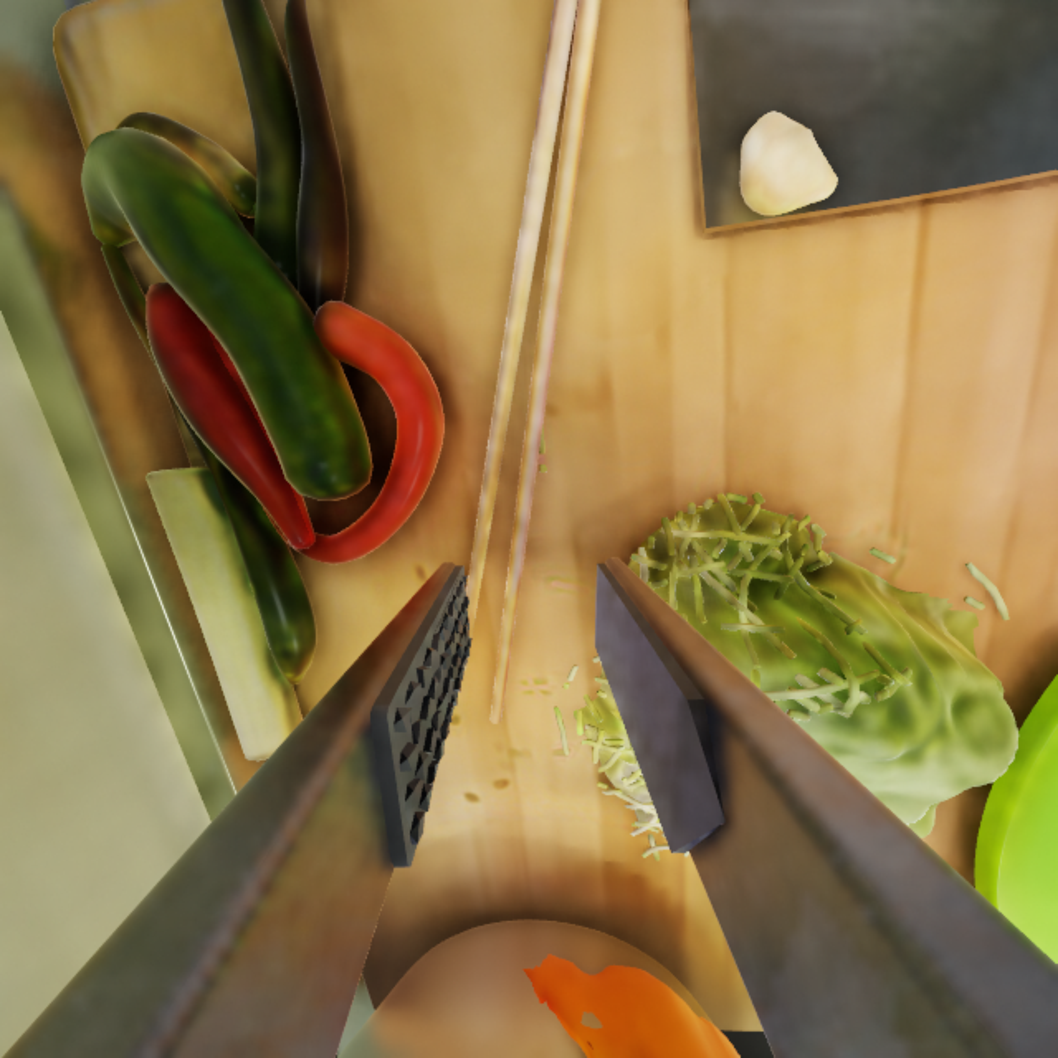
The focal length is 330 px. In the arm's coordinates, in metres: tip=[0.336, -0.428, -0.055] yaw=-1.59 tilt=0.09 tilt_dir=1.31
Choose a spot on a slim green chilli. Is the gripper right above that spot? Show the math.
Slim green chilli: pixel (273, 93)
Spot straight below the gripper: (538, 560)
Gap right in the image ≈ -0.071 m
Gap up in the image ≈ 0.142 m
Image right, in the arm's axes = (cos(yaw), sin(yaw)) = (cos(-1.59), sin(-1.59)) = (-0.019, -1.000)
Image up, in the arm's axes = (-sin(yaw), cos(yaw)) = (1.000, -0.019)
Move = gap right × image right + gap up × image up = -0.071 × (-0.019, -1.000) + 0.142 × (1.000, -0.019) = (0.143, 0.068) m
Goal = tip + move = (0.336, -0.428) + (0.143, 0.068) = (0.479, -0.360) m
Length of the move = √(0.143² + 0.068²) = 0.158 m
Lined up (within 0.02 m)? 0.158 ≥ 0.02, so no
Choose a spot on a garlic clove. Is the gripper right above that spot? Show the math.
Garlic clove: pixel (789, 182)
Spot straight below the gripper: (538, 560)
Gap right in the image ≈ 0.069 m
Gap up in the image ≈ 0.108 m
Image right, in the arm's axes = (cos(yaw), sin(yaw)) = (cos(-1.59), sin(-1.59)) = (-0.019, -1.000)
Image up, in the arm's axes = (-sin(yaw), cos(yaw)) = (1.000, -0.019)
Move = gap right × image right + gap up × image up = 0.069 × (-0.019, -1.000) + 0.108 × (1.000, -0.019) = (0.107, -0.071) m
Goal = tip + move = (0.336, -0.428) + (0.107, -0.071) = (0.443, -0.499) m
Length of the move = √(0.107² + (-0.071)²) = 0.128 m
Lined up (within 0.02 m)? 0.128 ≥ 0.02, so no
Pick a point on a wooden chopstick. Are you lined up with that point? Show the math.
Wooden chopstick: pixel (567, 156)
Spot straight below the gripper: (538, 560)
Gap right in the image ≈ 0.012 m
Gap up in the image ≈ 0.126 m
Image right, in the arm's axes = (cos(yaw), sin(yaw)) = (cos(-1.59), sin(-1.59)) = (-0.019, -1.000)
Image up, in the arm's axes = (-sin(yaw), cos(yaw)) = (1.000, -0.019)
Move = gap right × image right + gap up × image up = 0.012 × (-0.019, -1.000) + 0.126 × (1.000, -0.019) = (0.126, -0.014) m
Goal = tip + move = (0.336, -0.428) + (0.126, -0.014) = (0.462, -0.442) m
Length of the move = √(0.126² + (-0.014)²) = 0.127 m
Lined up (within 0.02 m)? 0.127 ≥ 0.02, so no
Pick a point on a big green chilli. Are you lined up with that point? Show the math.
Big green chilli: pixel (306, 432)
Spot straight below the gripper: (538, 560)
Gap right in the image ≈ -0.067 m
Gap up in the image ≈ 0.049 m
Image right, in the arm's axes = (cos(yaw), sin(yaw)) = (cos(-1.59), sin(-1.59)) = (-0.019, -1.000)
Image up, in the arm's axes = (-sin(yaw), cos(yaw)) = (1.000, -0.019)
Move = gap right × image right + gap up × image up = -0.067 × (-0.019, -1.000) + 0.049 × (1.000, -0.019) = (0.050, 0.066) m
Goal = tip + move = (0.336, -0.428) + (0.050, 0.066) = (0.386, -0.362) m
Length of the move = √(0.050² + 0.066²) = 0.083 m
Lined up (within 0.02 m)? 0.083 ≥ 0.02, so no
